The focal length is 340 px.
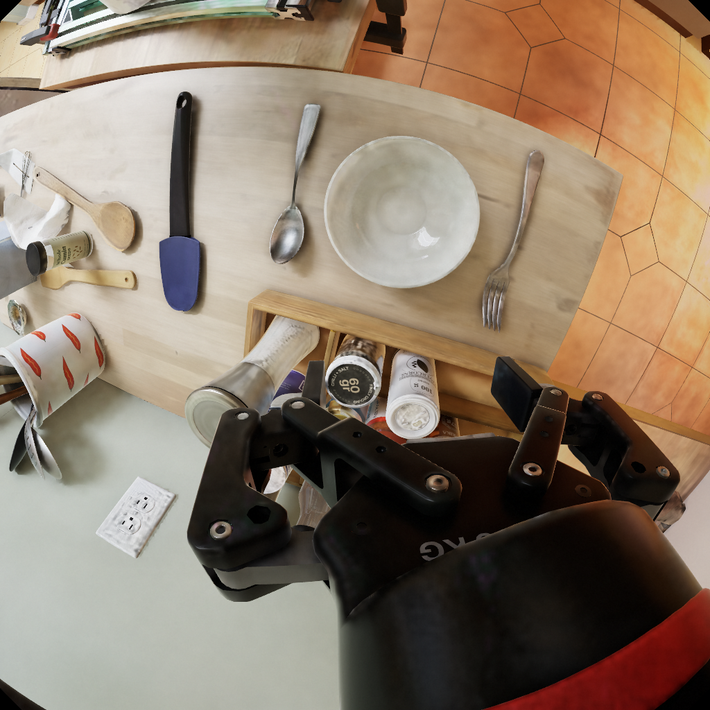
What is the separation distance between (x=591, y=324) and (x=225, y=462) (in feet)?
5.094

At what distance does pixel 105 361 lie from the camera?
1.650 ft

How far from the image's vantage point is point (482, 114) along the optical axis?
268 mm

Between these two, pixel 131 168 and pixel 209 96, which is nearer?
pixel 209 96

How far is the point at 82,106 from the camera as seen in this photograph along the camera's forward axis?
29.8cm

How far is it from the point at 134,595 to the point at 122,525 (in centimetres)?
9.7

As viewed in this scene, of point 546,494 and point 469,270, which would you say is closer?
point 546,494

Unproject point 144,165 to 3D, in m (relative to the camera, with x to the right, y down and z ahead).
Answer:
(-0.283, -0.255, 0.339)

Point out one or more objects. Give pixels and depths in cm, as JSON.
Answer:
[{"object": "white spice shaker", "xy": [419, 398], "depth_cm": 28.8}, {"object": "white bowl", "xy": [380, 216], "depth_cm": 33.2}, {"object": "utensil container", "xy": [58, 343], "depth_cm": 39.4}, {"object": "metal utensil", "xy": [530, 189], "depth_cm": 28.9}, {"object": "crumpled white tissue", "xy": [39, 222], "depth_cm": 36.3}, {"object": "spatula", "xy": [179, 261], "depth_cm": 38.1}]

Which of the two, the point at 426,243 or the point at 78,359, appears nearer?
the point at 426,243

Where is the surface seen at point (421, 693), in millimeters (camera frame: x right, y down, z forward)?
(8, 41, 25)

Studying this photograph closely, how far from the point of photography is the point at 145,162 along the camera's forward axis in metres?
0.337

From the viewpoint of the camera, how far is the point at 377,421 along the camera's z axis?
34.7 cm

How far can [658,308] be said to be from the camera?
1.096 metres

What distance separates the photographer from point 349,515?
7.2 centimetres

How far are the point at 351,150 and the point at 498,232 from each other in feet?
0.589

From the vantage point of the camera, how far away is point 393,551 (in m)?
0.062

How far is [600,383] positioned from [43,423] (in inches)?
76.62
